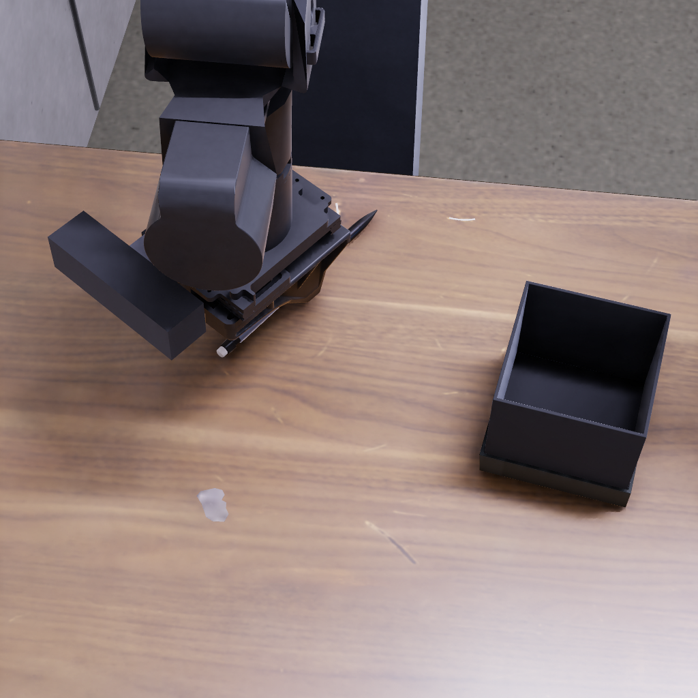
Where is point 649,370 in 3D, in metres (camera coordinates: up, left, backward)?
(-0.013, -0.178, -0.771)

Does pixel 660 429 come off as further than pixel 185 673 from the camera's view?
Yes

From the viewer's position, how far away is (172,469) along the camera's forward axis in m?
0.763

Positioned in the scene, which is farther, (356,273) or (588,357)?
(356,273)

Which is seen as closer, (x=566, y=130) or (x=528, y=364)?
(x=528, y=364)

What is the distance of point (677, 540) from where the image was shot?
73.5 cm

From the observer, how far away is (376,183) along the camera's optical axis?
88.3cm

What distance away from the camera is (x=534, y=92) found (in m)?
2.133

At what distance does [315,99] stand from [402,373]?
43.9 cm

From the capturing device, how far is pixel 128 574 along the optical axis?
72.6 centimetres

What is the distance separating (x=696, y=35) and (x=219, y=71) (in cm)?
175.3

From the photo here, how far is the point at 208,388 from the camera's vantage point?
79.3 cm

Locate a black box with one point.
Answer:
(568, 365)

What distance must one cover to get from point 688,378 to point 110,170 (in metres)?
0.408

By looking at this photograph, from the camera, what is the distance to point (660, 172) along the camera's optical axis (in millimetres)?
2035

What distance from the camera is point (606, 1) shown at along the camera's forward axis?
7.392 ft

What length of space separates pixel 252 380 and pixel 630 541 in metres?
0.244

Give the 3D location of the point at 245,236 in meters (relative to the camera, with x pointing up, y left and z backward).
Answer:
(0.052, 0.048, -0.601)
